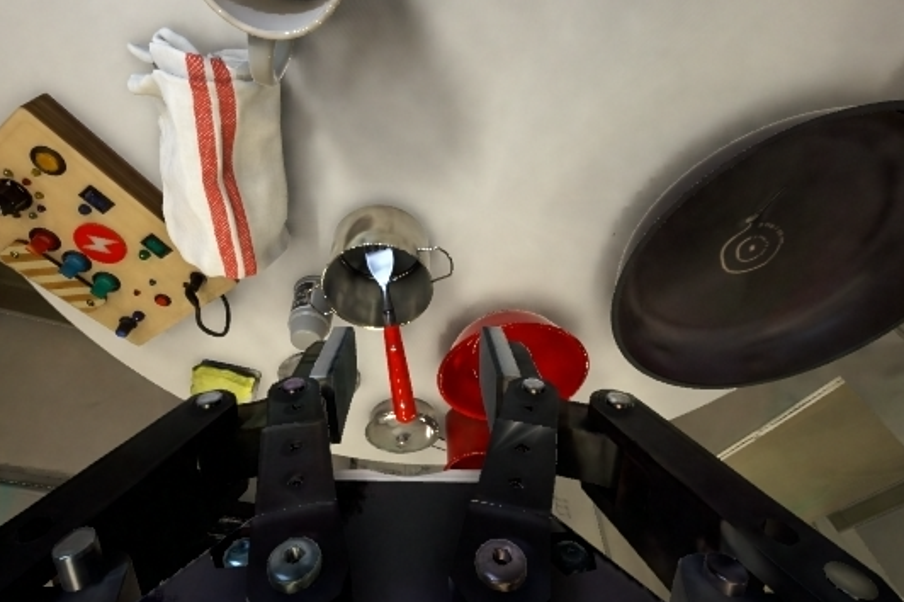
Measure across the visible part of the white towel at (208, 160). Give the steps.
True span ≈ 15.1 cm
Edges: (201, 54), (216, 275)
Span in pixels = √((216 − 201)² + (275 − 54)²) = 222 px
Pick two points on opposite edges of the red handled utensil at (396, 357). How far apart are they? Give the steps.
True span ≈ 15.6 cm
Edges: (378, 250), (407, 423)
Span in pixels = √((407 − 378)² + (423 − 250)²) = 175 px
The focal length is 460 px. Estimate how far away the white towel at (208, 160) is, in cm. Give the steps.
Distance from the camera = focal length × true span ÷ span in pixels = 460 × 15.1 ÷ 222 = 31.3 cm
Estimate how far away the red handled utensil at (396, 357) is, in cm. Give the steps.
Distance from the camera = focal length × true span ÷ span in pixels = 460 × 15.6 ÷ 175 = 41.0 cm
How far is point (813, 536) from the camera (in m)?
0.071
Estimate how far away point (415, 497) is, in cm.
8.1
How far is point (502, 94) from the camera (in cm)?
35.5
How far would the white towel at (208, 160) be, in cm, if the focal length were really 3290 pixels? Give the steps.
Distance from the camera = focal length × true span ÷ span in pixels = 3290 × 15.1 ÷ 222 = 223.8 cm
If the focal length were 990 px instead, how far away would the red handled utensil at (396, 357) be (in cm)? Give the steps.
Distance from the camera = focal length × true span ÷ span in pixels = 990 × 15.6 ÷ 175 = 88.3 cm
